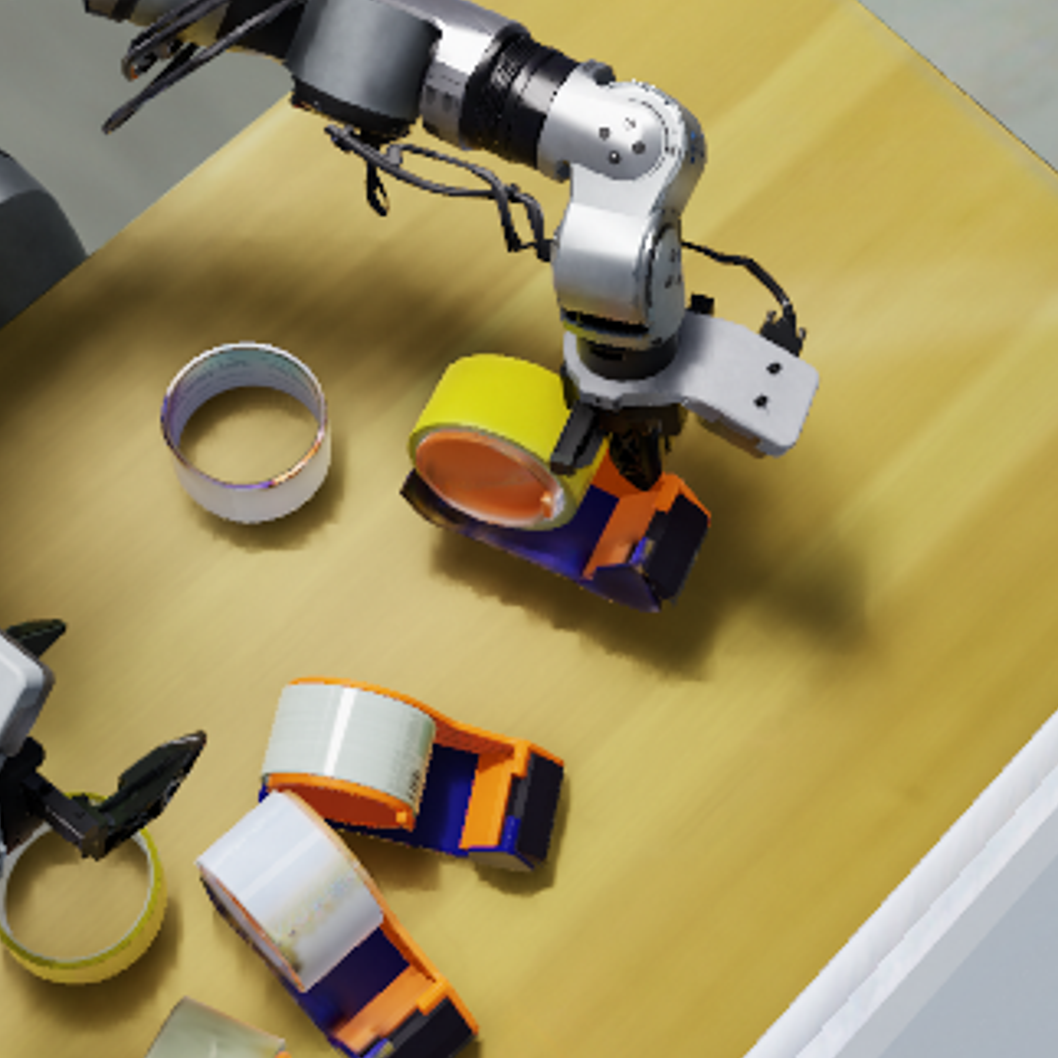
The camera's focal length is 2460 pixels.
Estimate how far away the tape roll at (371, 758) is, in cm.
120.7
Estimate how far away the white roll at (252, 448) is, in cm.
130.6
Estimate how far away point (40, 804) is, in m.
1.010
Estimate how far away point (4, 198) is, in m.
1.465
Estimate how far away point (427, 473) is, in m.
1.258
